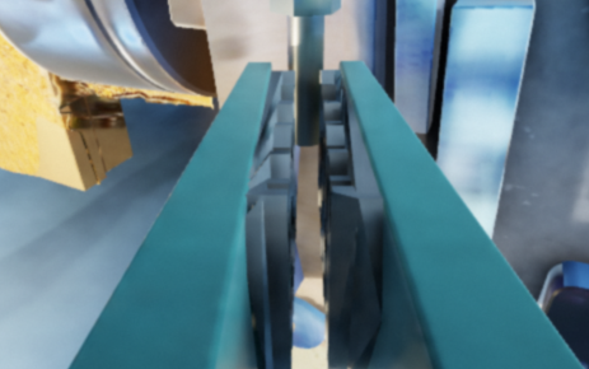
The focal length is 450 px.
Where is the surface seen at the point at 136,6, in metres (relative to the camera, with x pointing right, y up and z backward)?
(-0.091, 0.103, -0.259)

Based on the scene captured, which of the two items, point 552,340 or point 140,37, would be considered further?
point 140,37

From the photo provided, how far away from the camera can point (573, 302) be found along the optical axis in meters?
0.181

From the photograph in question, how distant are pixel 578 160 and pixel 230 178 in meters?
0.174

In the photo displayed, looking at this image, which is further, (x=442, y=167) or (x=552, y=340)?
(x=442, y=167)

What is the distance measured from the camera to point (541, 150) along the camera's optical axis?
0.572 ft

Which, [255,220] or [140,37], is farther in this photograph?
[140,37]

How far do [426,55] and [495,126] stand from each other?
0.113ft

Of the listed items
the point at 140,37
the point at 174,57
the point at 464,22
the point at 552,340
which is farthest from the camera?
the point at 174,57

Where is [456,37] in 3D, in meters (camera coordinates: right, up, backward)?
(0.052, 0.048, -0.145)

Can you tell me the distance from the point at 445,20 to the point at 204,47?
0.675 feet

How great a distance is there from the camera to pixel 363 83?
0.064 m

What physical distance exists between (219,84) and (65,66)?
0.184 meters

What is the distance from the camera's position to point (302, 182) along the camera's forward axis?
0.230 metres

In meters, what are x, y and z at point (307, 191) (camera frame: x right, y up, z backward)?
(0.007, -0.004, -0.231)

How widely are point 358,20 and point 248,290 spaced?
155mm

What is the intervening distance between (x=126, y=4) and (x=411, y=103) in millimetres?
180

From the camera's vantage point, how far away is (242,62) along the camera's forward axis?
20.8cm

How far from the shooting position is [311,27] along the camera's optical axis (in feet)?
0.222

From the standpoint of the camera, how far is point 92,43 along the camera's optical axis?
0.962 feet

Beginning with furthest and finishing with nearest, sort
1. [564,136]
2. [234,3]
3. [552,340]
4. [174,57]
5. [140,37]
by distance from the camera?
1. [174,57]
2. [140,37]
3. [234,3]
4. [564,136]
5. [552,340]

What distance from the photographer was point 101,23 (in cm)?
27.6

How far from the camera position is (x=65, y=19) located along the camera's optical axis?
28.2 cm
